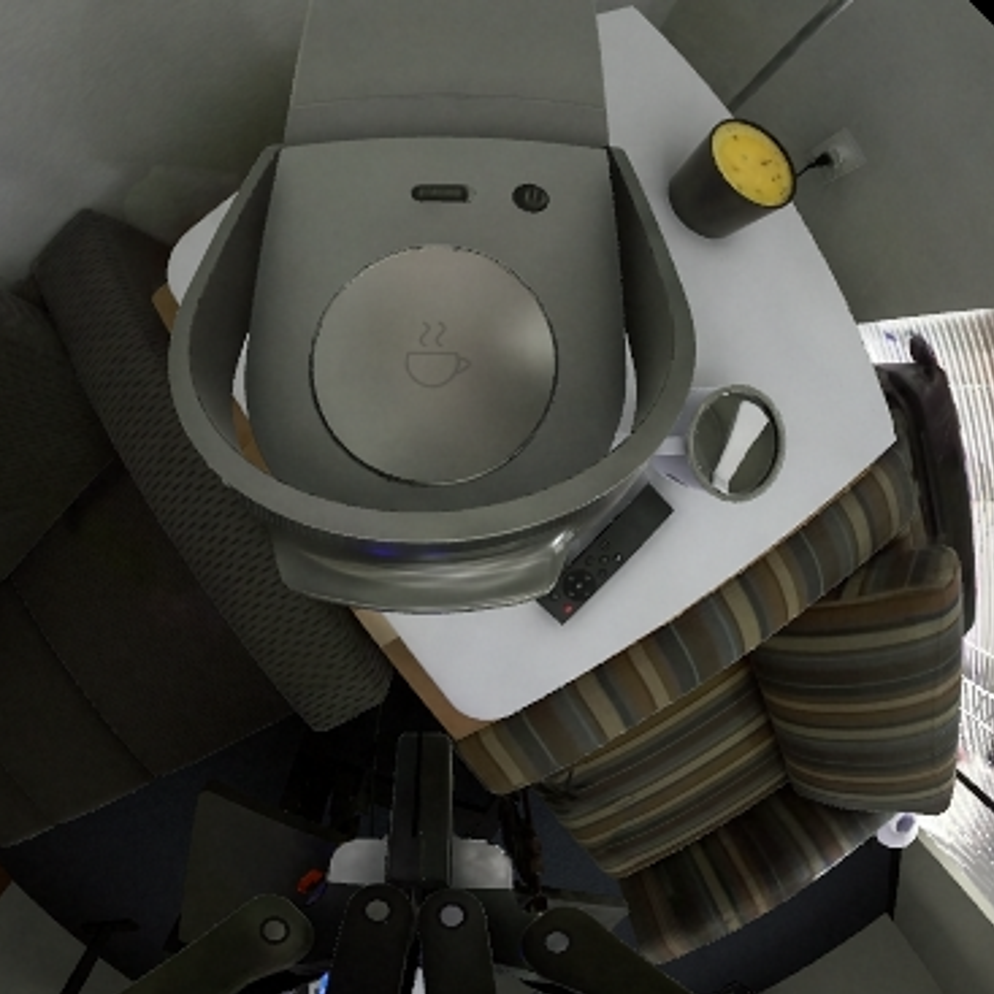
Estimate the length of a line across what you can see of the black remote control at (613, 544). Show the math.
True span: about 15.2 cm
Endpoints: (547, 611), (663, 495)
Apparent span = sqrt((663 - 547)^2 + (611 - 495)^2) = 164 px
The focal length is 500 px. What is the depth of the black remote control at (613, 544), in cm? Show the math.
Distance from the camera = focal length * true span / apparent span = 500 * 15.2 / 164 = 46.3 cm
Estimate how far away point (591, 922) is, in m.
0.066
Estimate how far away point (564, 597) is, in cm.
45.4
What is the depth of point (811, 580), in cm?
52.0
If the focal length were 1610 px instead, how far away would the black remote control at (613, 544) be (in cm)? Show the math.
Distance from the camera = focal length * true span / apparent span = 1610 * 15.2 / 164 = 149.2 cm
